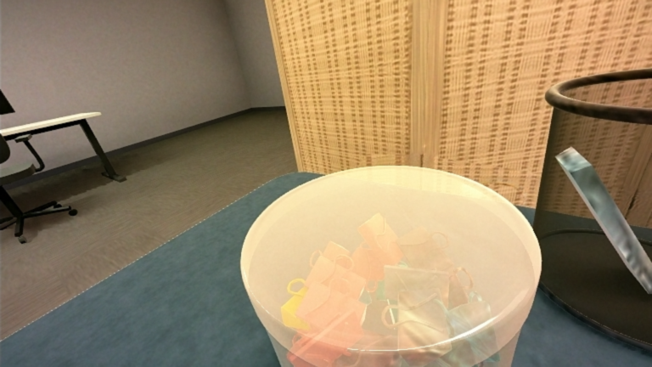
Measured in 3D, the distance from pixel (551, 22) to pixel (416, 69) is 9.5 inches.
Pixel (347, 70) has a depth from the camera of 25.2 inches.
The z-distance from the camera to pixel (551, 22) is 18.5 inches.
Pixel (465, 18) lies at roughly 18.4 inches from the camera.
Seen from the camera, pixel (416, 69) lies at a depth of 20.3 inches.
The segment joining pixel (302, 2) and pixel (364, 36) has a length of 8.4 inches.
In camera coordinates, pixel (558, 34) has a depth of 18.8 inches.
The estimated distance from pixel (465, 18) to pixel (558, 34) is 7.0 inches.
